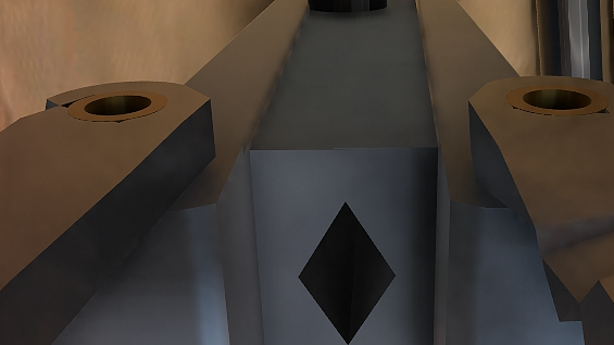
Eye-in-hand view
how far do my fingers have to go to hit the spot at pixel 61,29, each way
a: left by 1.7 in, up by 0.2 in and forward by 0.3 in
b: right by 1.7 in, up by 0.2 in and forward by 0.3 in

a

